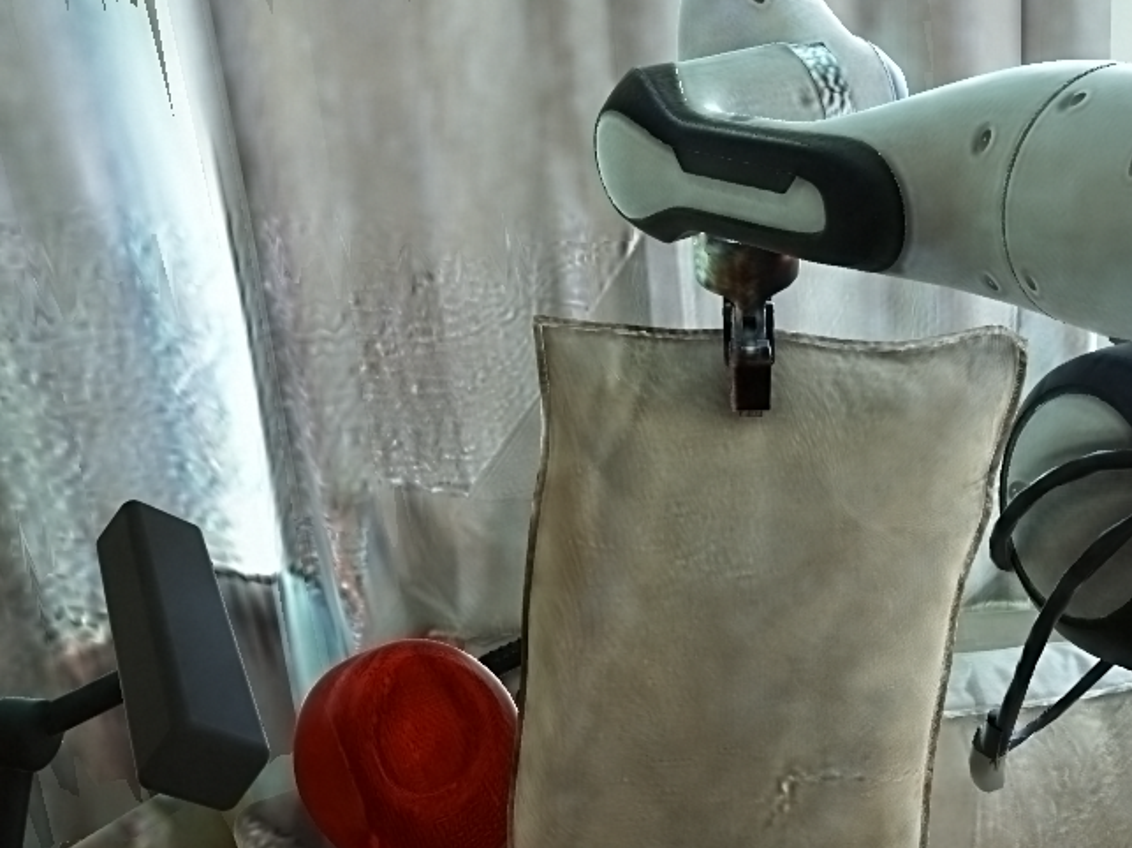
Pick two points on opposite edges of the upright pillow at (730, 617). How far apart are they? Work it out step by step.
Actual size ~ 33.4 cm
Endpoints: (523, 607), (955, 629)
Size in the image = sqrt((955 - 523)**2 + (629 - 607)**2) = 433 px
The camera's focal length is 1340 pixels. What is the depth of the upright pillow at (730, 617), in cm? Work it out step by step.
Distance = focal length * actual size / size in the image = 1340 * 33.4 / 433 = 103.4 cm
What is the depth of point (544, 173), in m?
1.35
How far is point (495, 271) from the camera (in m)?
1.35
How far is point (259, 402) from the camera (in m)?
1.39
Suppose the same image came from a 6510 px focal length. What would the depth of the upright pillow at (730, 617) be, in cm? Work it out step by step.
Distance = focal length * actual size / size in the image = 6510 * 33.4 / 433 = 502.2 cm
